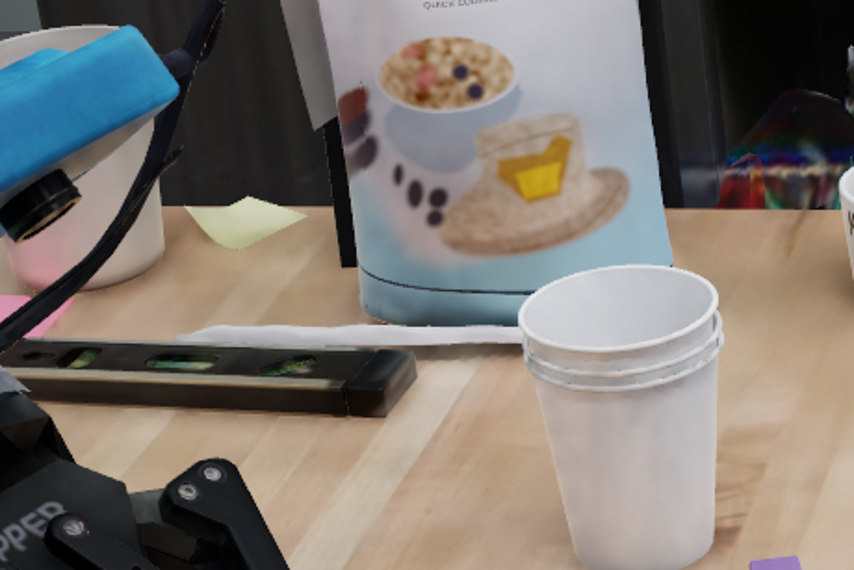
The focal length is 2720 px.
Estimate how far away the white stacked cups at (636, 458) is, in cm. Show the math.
Actual size ≈ 6.4 cm
Edges: (555, 468), (716, 450)
Apparent size = √((716 − 555)² + (468 − 450)²) = 162 px
Depth = focal length × actual size / apparent size = 2720 × 6.4 / 162 = 107.5 cm
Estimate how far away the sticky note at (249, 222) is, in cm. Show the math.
Actual size ≈ 5.7 cm
Edges: (202, 230), (304, 214)
Apparent size = √((304 − 202)² + (230 − 214)²) = 103 px
Depth = focal length × actual size / apparent size = 2720 × 5.7 / 103 = 150.5 cm
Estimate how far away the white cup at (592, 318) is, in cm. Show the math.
Actual size ≈ 7.9 cm
Edges: (518, 318), (712, 318)
Apparent size = 712 − 518 = 194 px
Depth = focal length × actual size / apparent size = 2720 × 7.9 / 194 = 110.8 cm
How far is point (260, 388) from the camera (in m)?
1.25
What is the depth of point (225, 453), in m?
1.22
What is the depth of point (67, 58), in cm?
66.0
